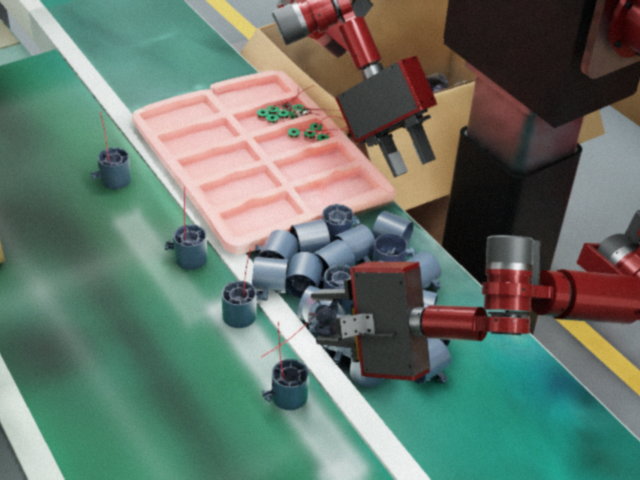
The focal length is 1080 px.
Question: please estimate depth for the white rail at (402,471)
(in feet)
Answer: 4.9 ft

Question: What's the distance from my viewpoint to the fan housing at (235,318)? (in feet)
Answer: 5.5 ft

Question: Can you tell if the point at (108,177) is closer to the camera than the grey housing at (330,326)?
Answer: No

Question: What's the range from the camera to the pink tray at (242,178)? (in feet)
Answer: 6.3 ft

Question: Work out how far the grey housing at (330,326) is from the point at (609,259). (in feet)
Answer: 1.3 ft

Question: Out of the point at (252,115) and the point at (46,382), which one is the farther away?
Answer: The point at (252,115)

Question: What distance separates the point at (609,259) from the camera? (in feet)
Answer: 4.9 ft

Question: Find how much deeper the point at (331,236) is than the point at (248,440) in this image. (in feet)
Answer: 0.9 ft

